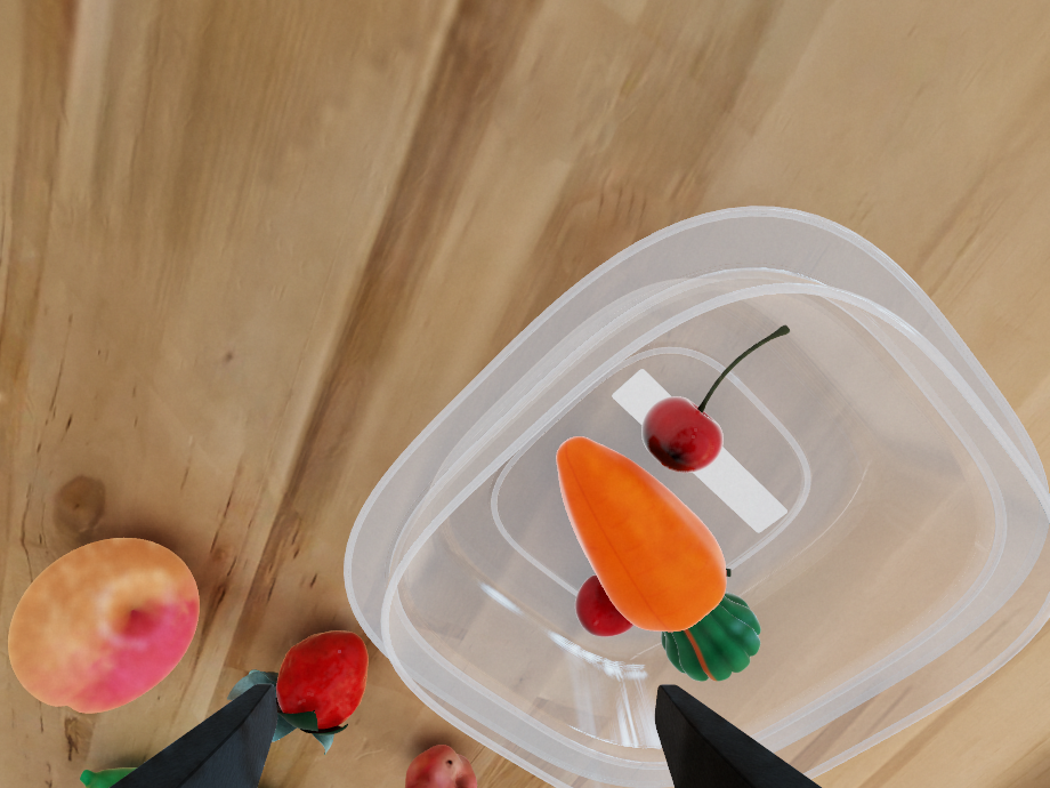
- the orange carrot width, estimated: 4 centimetres
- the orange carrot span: 9 centimetres
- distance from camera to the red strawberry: 20 centimetres
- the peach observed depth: 16 centimetres
